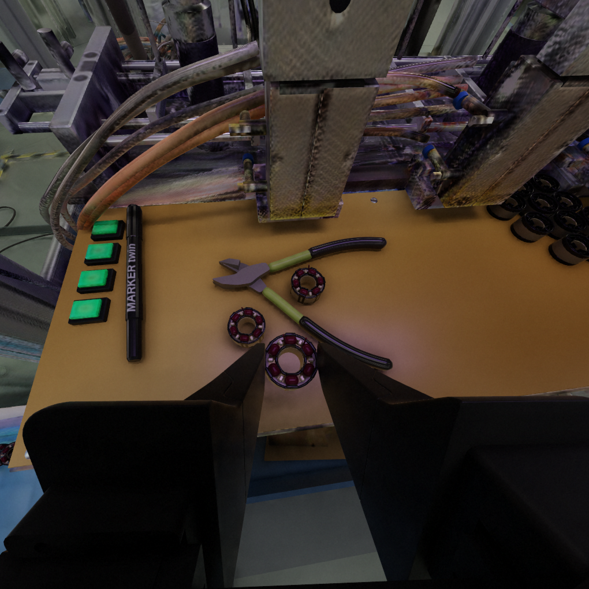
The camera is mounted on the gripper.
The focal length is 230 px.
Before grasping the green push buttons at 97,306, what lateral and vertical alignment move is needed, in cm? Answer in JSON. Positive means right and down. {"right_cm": -13.5, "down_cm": -0.4}
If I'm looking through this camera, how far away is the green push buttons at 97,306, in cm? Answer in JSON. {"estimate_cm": 16.7}
